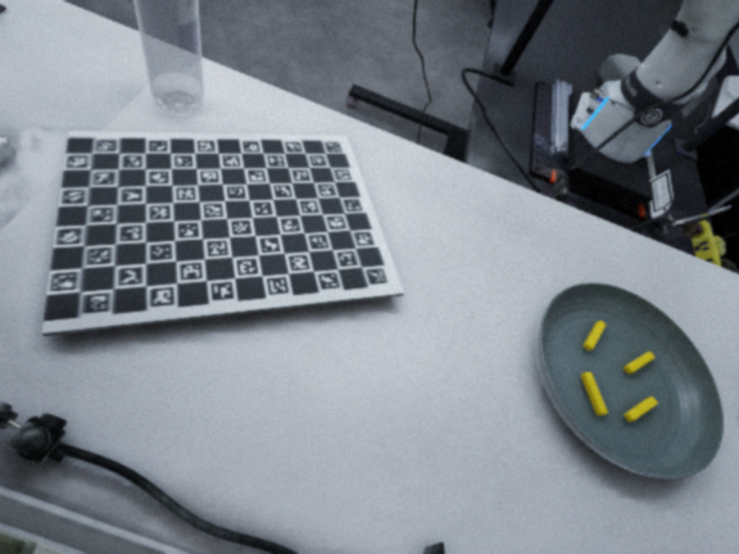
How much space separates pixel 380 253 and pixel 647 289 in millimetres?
439

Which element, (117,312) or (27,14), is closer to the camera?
(117,312)

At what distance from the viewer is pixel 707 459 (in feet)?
1.692

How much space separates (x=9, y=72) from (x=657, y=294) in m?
0.996

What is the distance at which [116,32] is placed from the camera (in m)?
0.673

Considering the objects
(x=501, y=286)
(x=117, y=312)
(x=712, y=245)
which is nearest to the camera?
(x=117, y=312)

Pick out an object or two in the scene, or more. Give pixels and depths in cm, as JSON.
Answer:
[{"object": "checkerboard calibration board", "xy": [313, 221], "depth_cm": 56.3}, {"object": "grey-green plate", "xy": [688, 409], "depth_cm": 57.7}, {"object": "black clamp", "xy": [31, 435], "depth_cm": 34.4}]

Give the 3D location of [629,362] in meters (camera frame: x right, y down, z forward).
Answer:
(0.350, 0.115, 0.598)

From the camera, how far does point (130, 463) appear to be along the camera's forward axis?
0.389 meters

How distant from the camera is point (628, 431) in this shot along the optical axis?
0.542 meters

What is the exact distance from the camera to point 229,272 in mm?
488

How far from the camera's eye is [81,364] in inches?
16.51

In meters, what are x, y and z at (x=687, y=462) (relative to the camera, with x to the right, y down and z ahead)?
(0.373, 0.218, 0.523)

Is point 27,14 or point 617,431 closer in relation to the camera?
point 617,431

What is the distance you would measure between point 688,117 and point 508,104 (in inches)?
40.53

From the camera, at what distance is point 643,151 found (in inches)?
36.79

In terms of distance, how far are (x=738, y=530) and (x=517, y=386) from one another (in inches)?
11.60

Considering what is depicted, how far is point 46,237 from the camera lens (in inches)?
18.70
